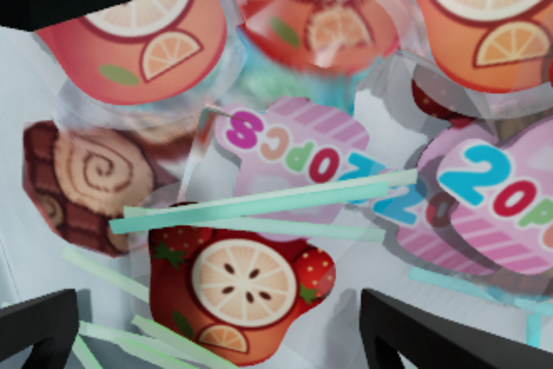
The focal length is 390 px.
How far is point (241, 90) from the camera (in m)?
0.107
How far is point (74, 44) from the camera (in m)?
0.105
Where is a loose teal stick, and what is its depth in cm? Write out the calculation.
Pixel: (333, 197)
Edges: (110, 227), (387, 188)
Size in the image = √((387 - 110)² + (227 - 188)²) = 280 px
True size ≈ 7.8 cm
Distance = focal length · true size / size in the image = 390 · 7.8 / 280 = 10.9 cm
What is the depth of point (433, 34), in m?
0.091
